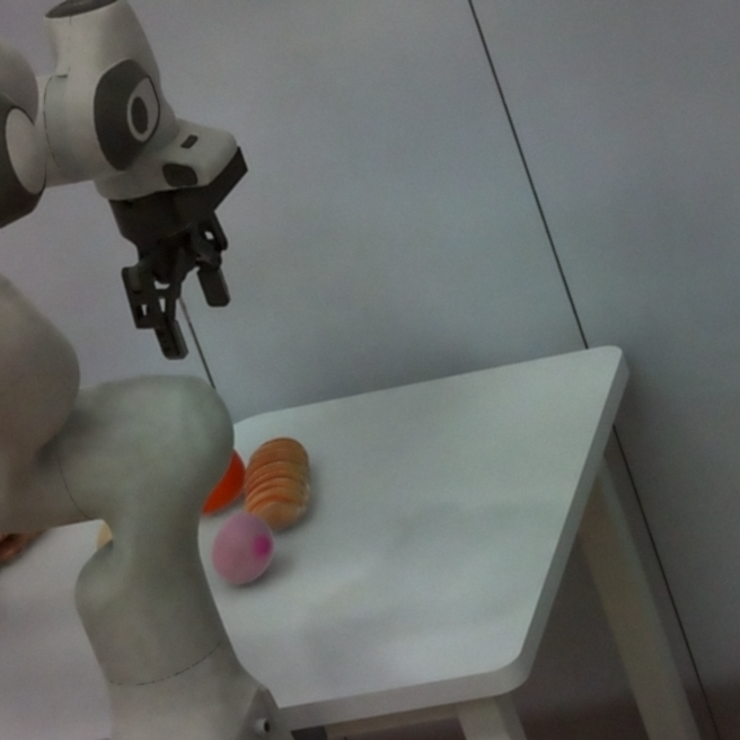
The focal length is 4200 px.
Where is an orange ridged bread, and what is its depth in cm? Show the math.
Pixel: (275, 464)
Edges: (244, 483), (311, 486)
Span in pixels = √((311 - 244)² + (486 - 483)²) = 67 px
True span ≈ 6.6 cm
Depth = focal length × true span / span in pixels = 4200 × 6.6 / 67 = 413.7 cm
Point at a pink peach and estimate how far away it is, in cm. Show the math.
Pixel: (237, 539)
Edges: (227, 580), (259, 516)
Span in pixels = √((259 - 227)² + (580 - 516)²) = 72 px
True span ≈ 6.7 cm
Depth = focal length × true span / span in pixels = 4200 × 6.7 / 72 = 390.8 cm
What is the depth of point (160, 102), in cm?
370.1
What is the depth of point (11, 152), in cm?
319.6
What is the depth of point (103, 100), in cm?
358.0
